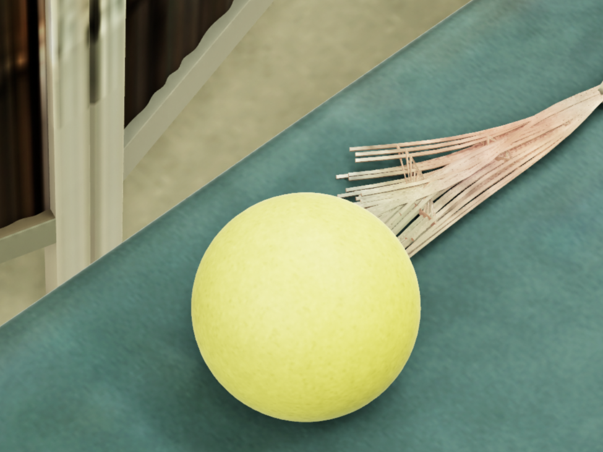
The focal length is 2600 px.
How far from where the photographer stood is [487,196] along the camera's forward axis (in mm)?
653

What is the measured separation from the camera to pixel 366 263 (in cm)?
58.0

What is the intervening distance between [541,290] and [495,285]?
0.037 ft

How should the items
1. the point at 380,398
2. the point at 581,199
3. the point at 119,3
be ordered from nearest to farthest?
1. the point at 380,398
2. the point at 581,199
3. the point at 119,3

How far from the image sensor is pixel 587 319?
0.636m

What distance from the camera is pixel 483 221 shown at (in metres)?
0.652

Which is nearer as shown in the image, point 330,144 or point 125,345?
point 125,345

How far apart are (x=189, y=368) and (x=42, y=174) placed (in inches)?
31.83

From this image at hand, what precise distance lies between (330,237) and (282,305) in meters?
0.019

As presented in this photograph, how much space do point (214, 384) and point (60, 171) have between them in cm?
80.2

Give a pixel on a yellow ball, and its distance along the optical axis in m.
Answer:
(334,298), 0.574 m

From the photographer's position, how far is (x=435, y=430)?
613 mm

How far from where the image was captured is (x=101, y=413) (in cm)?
61.0

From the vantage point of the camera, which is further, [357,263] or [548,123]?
[548,123]

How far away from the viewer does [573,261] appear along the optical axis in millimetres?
646

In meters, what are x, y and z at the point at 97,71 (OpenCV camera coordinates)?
(-0.108, -0.082, 1.373)

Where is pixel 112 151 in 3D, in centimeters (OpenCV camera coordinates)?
(-10.5, -4.1, 144.0)

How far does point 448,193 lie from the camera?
65.4 centimetres
